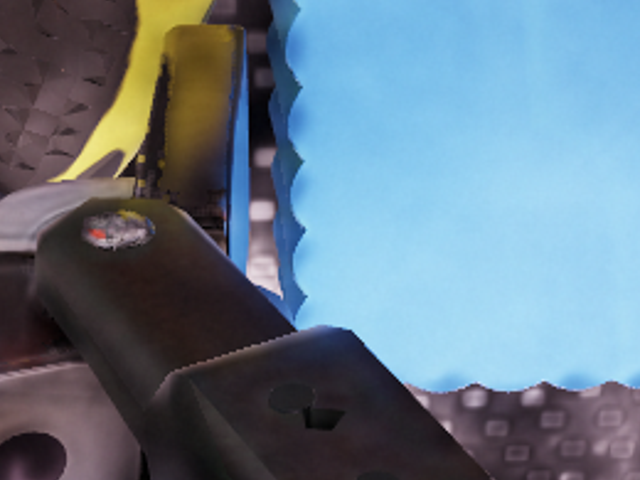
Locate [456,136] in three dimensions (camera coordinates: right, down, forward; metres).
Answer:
(0.013, -0.010, 0.159)

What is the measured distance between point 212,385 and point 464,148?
0.243 feet

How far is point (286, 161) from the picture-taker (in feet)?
0.541

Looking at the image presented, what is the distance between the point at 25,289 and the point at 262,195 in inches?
3.02

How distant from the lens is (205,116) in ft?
0.437

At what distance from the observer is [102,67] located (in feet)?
0.500

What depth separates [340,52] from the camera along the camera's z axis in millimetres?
154

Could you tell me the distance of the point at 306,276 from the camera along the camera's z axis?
16.6cm

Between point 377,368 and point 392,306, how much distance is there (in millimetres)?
76

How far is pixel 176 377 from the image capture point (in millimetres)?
92

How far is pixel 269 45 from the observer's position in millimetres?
176

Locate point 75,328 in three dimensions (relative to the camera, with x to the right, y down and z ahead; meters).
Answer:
(-0.016, 0.006, 0.107)

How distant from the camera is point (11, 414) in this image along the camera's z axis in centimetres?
10.8

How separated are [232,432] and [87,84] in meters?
0.073

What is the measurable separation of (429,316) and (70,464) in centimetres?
6.4

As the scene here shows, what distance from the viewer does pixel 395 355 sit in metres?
0.171

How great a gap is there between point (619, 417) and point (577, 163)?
0.058 metres

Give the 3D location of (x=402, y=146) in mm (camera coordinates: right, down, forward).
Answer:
(8, -9, 159)
